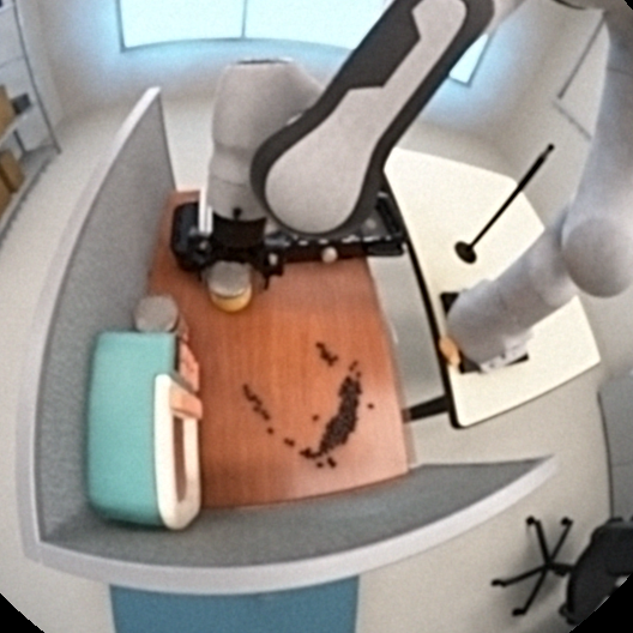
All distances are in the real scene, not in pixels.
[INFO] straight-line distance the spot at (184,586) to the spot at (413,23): 39.5 centimetres
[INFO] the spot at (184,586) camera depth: 13.3 centimetres
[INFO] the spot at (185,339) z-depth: 43.5 centimetres
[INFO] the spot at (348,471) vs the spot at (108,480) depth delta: 19.2 centimetres
